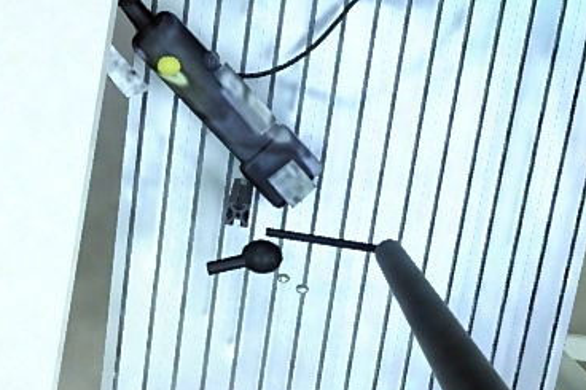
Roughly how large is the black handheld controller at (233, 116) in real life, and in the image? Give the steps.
Actual span ~ 24.0 cm
Endpoints: (129, 4), (307, 195)
Span in pixels = sqrt((307 - 129)**2 + (195 - 4)**2) = 261 px
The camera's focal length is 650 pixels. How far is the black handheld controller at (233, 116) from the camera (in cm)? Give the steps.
Depth = focal length * actual span / span in pixels = 650 * 24.0 / 261 = 59.8 cm
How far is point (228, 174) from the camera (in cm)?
65.3
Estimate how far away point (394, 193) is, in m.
0.658
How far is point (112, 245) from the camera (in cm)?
143.0
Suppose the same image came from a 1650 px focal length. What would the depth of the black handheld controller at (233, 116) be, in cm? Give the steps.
Depth = focal length * actual span / span in pixels = 1650 * 24.0 / 261 = 151.7 cm
